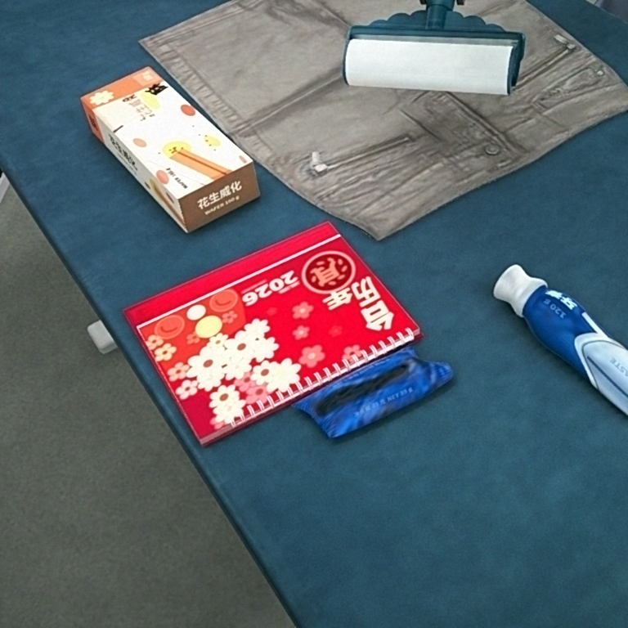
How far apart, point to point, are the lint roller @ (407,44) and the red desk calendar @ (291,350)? around 318 millimetres
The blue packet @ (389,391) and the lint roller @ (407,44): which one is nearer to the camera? the blue packet
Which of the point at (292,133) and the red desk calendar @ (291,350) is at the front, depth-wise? the red desk calendar @ (291,350)
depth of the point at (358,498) around 662 millimetres
